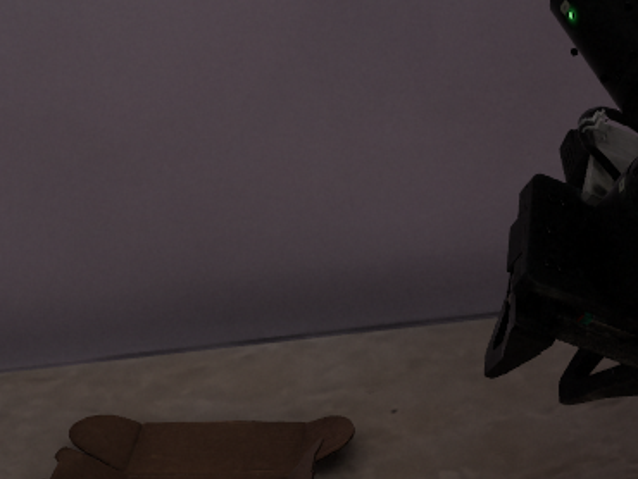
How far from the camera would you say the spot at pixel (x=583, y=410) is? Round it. Depth: 1.03 m.
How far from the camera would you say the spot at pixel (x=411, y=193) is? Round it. Depth: 1.17 m.
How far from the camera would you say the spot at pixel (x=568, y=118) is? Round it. Depth: 1.16 m.
